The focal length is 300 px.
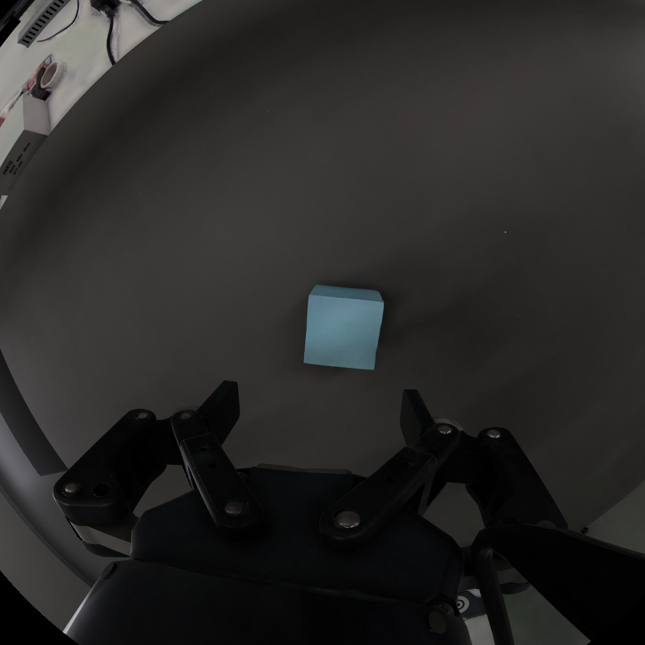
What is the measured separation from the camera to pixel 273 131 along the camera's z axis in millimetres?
252

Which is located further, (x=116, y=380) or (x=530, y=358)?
(x=116, y=380)

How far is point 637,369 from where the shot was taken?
0.279m

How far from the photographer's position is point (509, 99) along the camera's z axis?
0.214 metres

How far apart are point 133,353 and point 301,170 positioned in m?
0.305

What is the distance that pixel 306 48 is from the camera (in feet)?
0.725

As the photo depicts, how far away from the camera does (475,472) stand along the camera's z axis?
0.301ft

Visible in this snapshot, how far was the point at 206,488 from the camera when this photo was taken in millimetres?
64

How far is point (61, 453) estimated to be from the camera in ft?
1.435

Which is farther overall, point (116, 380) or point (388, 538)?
point (116, 380)

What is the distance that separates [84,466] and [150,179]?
31.9 centimetres

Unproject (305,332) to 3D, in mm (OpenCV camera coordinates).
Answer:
(-18, 10, 304)

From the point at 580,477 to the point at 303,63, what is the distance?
2.451 feet

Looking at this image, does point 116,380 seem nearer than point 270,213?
No

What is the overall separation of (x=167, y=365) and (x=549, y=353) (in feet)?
1.529

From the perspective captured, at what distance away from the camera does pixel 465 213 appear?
257mm

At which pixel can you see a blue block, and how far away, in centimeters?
(336, 336), 24.1 centimeters

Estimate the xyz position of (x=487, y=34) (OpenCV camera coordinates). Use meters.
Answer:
(0.194, -0.334, 0.189)
